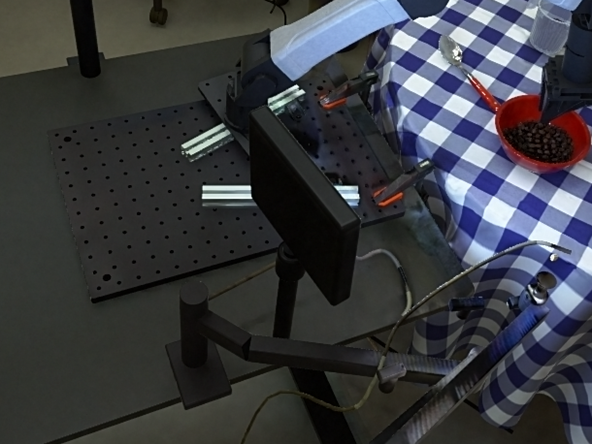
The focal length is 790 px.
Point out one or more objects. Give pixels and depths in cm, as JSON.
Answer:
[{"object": "red bowl", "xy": [506, 117], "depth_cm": 130.6}]

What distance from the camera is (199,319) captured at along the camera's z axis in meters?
0.904

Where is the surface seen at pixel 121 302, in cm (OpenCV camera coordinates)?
(-22.3, 10.3, 105.4)

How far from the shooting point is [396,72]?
1.396 meters

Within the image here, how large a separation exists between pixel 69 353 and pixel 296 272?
332mm

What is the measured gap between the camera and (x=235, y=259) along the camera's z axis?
1094mm

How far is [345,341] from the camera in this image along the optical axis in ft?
3.439

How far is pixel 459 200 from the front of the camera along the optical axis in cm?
125.3

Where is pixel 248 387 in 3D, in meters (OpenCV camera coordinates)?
(-0.102, 0.371, 1.822)

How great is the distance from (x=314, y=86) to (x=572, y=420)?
814 mm

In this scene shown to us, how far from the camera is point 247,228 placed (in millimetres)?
1124

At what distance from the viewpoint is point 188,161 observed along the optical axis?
118.8 cm

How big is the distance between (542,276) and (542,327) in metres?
0.488

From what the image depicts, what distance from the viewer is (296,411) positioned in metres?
1.795
